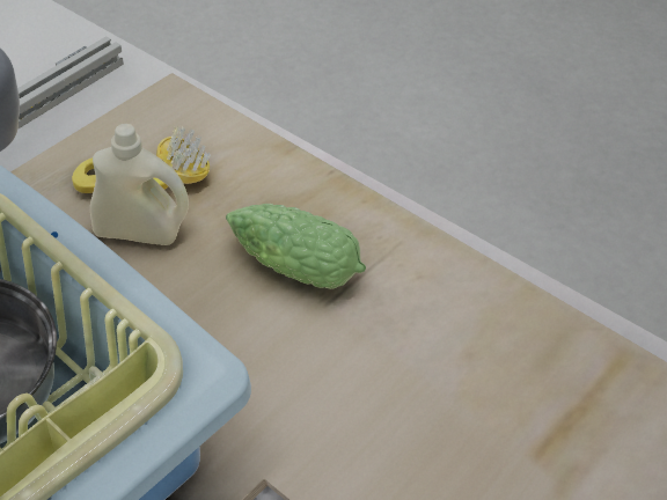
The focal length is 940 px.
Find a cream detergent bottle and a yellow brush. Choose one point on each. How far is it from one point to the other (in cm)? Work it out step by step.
Cream detergent bottle: at (143, 211), depth ≈ 59.4 cm
Yellow brush: at (180, 159), depth ≈ 63.4 cm
Difference across the image ≈ 4.2 cm
Depth difference = 63.4 − 59.4 = 4.0 cm
Distance = √(difference across the image² + depth difference²) = √(4.2² + 4.0²) = 5.8 cm
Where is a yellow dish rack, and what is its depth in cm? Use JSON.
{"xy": [57, 463], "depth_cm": 40.4}
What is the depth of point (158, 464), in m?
0.418
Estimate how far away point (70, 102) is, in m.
0.739
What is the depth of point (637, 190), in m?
1.724
